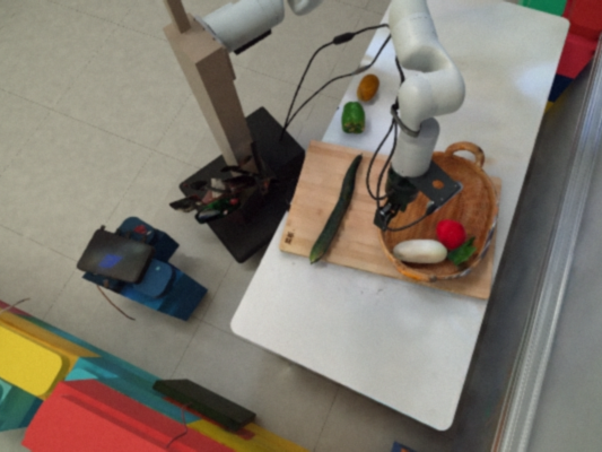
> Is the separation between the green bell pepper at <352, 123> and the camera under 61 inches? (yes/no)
yes
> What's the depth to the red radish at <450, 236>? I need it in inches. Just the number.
39.5
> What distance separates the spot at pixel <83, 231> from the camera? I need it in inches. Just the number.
70.0
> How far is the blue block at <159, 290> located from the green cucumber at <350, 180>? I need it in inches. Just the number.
28.3
